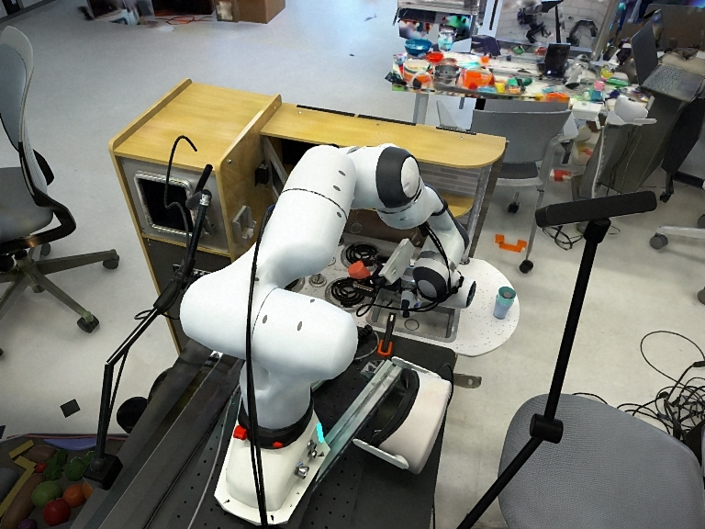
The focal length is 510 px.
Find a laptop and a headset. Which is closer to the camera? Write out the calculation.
Laptop: at (654, 81), depth ≈ 243.8 cm
Headset: at (408, 432), depth ≈ 85.7 cm
Compare the depths: 85.7 < 243.8
Answer: headset
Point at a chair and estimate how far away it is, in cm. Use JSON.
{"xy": [31, 184], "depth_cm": 164.7}
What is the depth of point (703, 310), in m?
2.243
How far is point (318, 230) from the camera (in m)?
0.721
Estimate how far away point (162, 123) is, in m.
1.278
